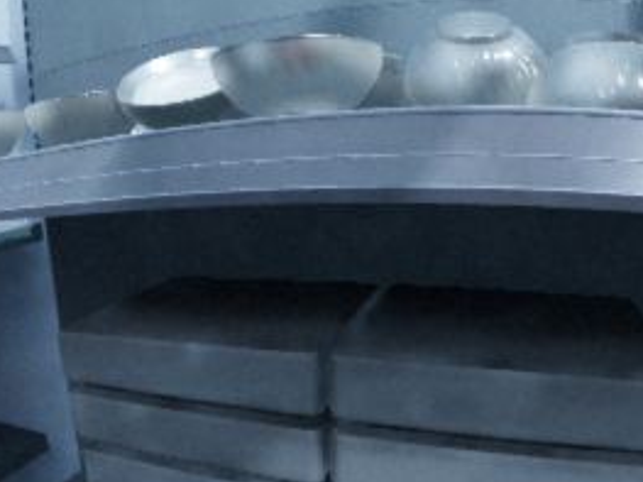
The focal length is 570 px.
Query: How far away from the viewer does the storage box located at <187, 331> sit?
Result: 41.5 centimeters
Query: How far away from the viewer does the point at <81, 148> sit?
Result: 33.5 centimeters
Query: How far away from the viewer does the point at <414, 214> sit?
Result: 58.7 centimeters
